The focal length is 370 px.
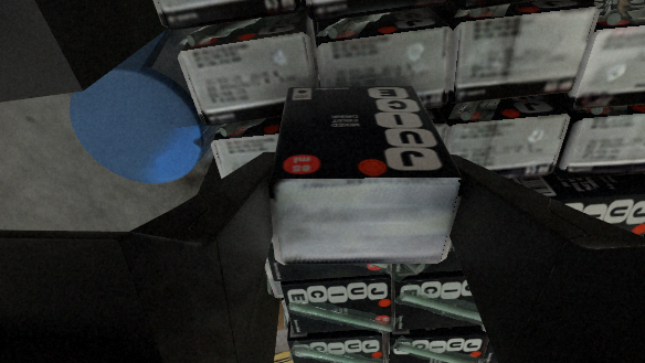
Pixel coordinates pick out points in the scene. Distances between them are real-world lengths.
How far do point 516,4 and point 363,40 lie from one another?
0.193 feet

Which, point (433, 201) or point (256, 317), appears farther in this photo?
point (256, 317)

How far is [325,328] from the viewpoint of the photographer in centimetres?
22.2

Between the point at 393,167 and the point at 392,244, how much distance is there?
23 millimetres

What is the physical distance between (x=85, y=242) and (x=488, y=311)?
8.1cm

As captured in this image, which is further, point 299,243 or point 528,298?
point 299,243

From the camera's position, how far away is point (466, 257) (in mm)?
92

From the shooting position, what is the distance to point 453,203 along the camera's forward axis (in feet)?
0.310

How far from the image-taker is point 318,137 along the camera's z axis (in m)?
0.105

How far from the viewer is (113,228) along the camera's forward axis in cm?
151.0

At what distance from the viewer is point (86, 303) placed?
0.040 metres

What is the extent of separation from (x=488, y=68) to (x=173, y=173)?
98.7cm

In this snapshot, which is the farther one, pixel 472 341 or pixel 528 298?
pixel 472 341

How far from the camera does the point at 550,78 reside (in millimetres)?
142

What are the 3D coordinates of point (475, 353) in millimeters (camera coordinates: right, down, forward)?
(99, 112, 238)

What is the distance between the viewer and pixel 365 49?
136 millimetres

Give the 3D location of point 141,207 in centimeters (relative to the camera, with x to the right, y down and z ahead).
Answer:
(-70.9, 10.5, 145.1)
